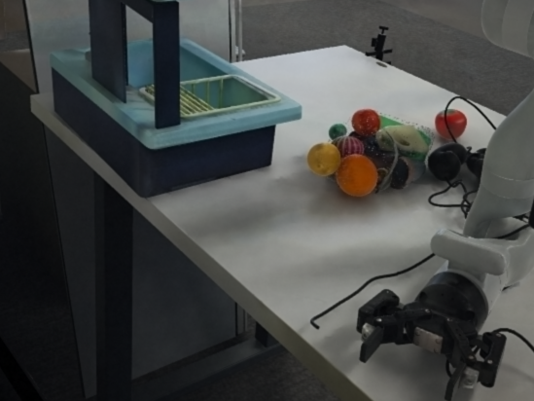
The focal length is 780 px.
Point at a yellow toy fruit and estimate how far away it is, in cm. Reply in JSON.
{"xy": [324, 160], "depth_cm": 113.2}
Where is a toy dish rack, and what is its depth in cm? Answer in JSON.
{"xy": [221, 110], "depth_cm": 112.5}
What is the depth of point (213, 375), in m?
1.80
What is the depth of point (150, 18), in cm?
100.2
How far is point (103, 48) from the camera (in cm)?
115.5
